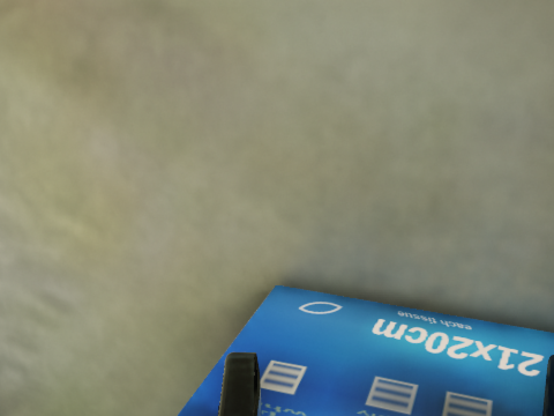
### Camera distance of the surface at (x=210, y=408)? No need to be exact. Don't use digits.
seventeen centimetres

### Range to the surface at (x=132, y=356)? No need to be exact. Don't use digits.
twenty-seven centimetres

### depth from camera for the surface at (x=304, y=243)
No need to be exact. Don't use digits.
twenty-two centimetres

